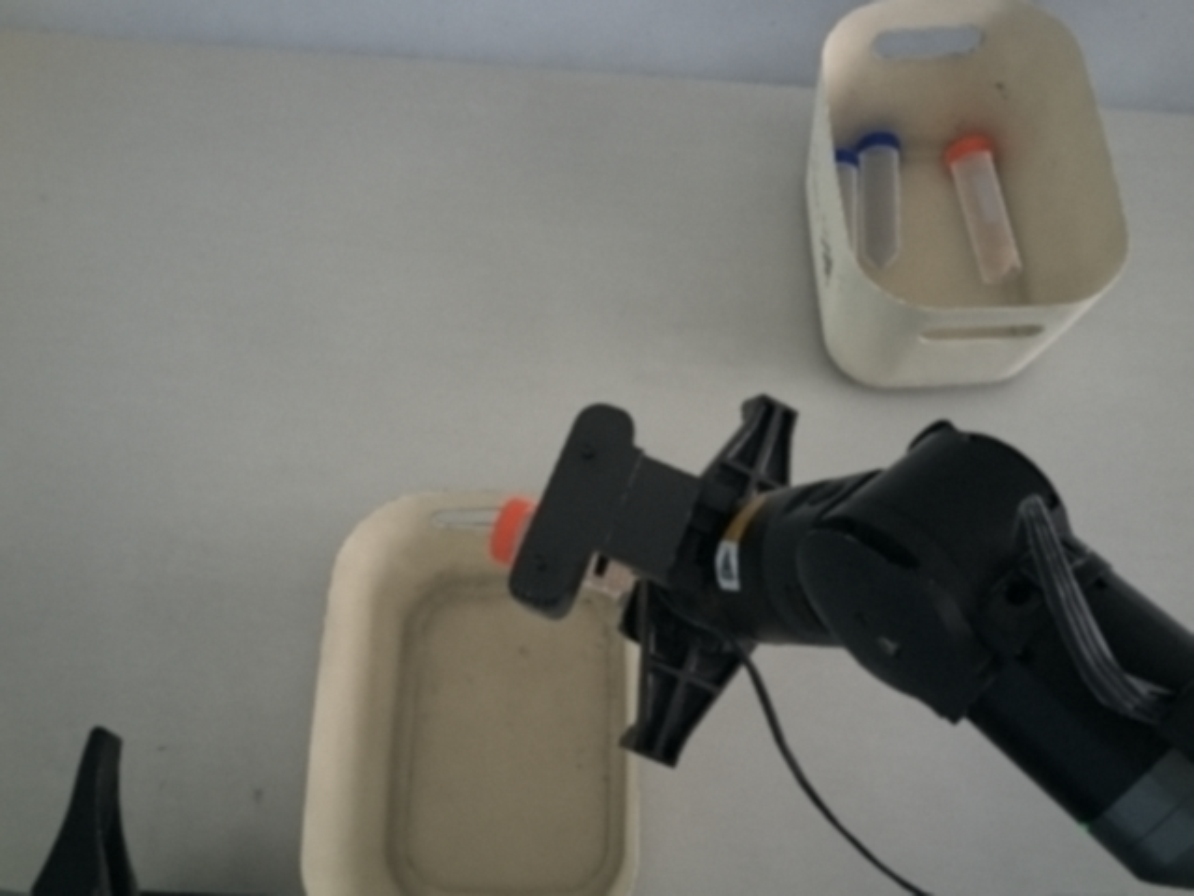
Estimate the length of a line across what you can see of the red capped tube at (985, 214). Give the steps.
Physical size ≈ 10.5 cm
Opposite edges: (968, 153), (1004, 281)
Size in the image = √((1004 - 968)² + (281 - 153)²) = 133 px
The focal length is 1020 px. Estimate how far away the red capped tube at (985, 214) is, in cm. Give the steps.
Depth = focal length × physical size / size in the image = 1020 × 10.5 / 133 = 80.5 cm
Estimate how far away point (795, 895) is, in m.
0.641
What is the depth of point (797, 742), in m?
0.675
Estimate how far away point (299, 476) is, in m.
0.761
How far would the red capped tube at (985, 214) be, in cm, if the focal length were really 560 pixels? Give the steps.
Depth = focal length × physical size / size in the image = 560 × 10.5 / 133 = 44.2 cm
